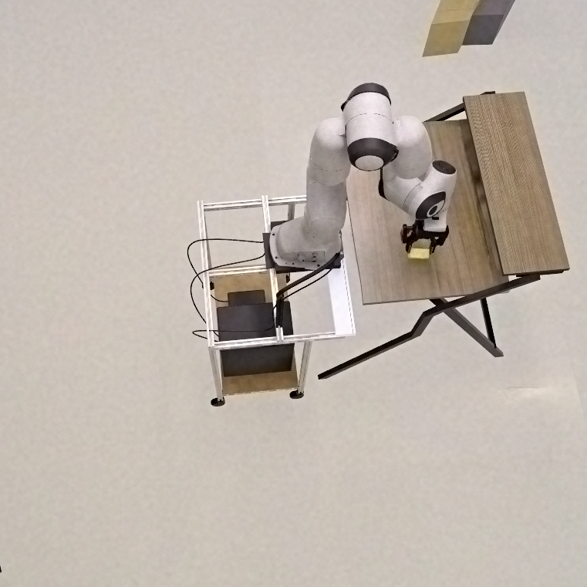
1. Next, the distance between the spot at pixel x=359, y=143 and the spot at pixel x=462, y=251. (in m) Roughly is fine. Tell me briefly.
Estimated: 0.8 m.
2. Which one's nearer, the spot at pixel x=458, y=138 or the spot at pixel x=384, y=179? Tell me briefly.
Closer: the spot at pixel x=384, y=179
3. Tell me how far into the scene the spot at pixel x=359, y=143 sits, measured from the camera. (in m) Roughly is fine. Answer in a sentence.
The camera is 1.9 m from the spot at pixel x=359, y=143.
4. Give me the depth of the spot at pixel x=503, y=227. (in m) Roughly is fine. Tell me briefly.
2.5 m, roughly.
